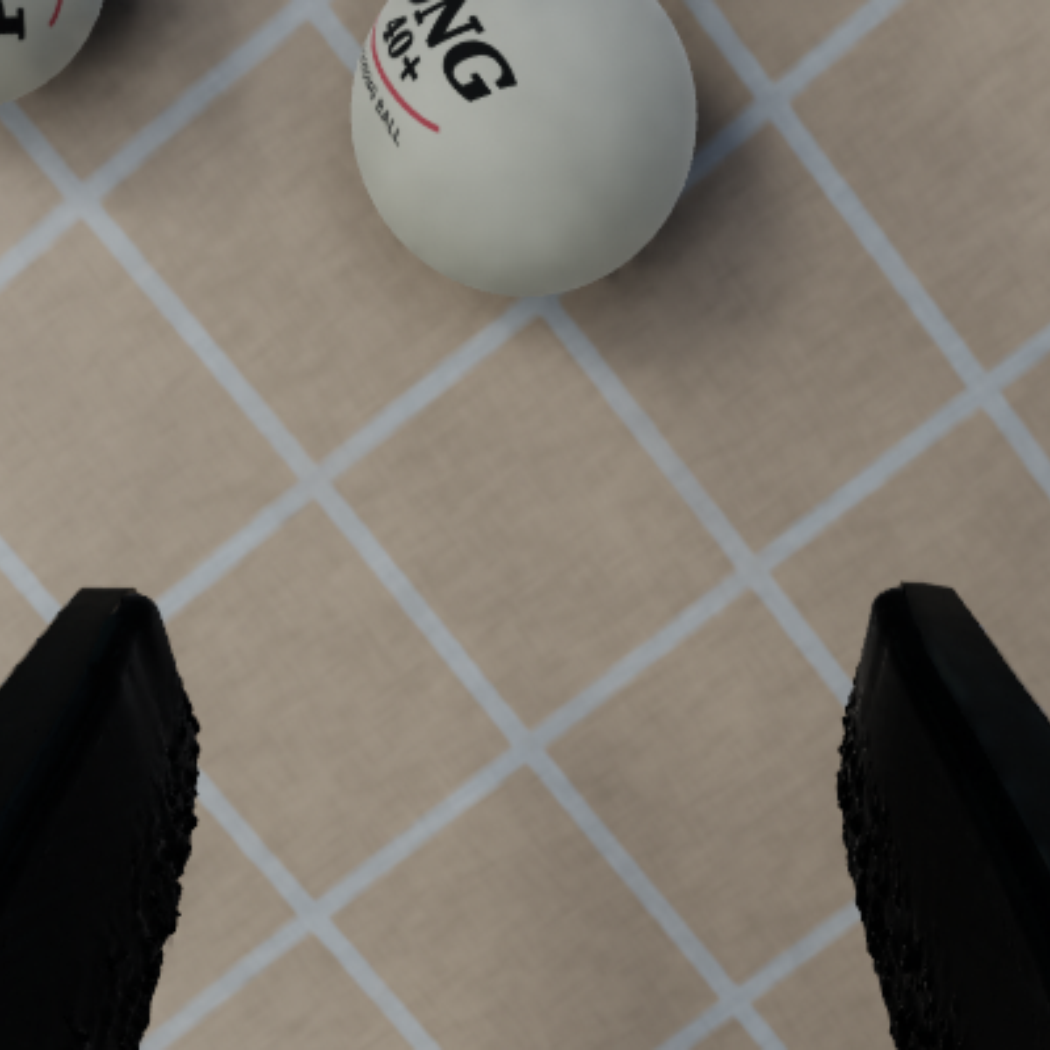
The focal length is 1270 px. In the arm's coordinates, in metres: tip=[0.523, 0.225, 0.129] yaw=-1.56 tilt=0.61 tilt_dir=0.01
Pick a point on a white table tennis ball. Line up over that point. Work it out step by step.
White table tennis ball: at (523, 106)
Where the gripper would land: (536, 543)
Offset right in the picture ≈ 0.000 m
Offset up in the picture ≈ 0.050 m
Picture right, in the arm's axes = (cos(yaw), sin(yaw)) = (cos(-1.56), sin(-1.56)) = (0.011, -1.000)
Picture up, in the arm's axes = (-sin(yaw), cos(yaw)) = (1.000, 0.011)
Move = offset right * picture right + offset up * picture up = 0.000 * (0.011, -1.000) + 0.050 * (1.000, 0.011) = (0.050, 0.001) m
New position = tip + move = (0.523, 0.225) + (0.050, 0.001) = (0.573, 0.226) m
Length of the move = sqrt(0.050^2 + 0.001^2) = 0.050 m
Already lined up (within 0.02 m)? 0.050 >= 0.02, so no
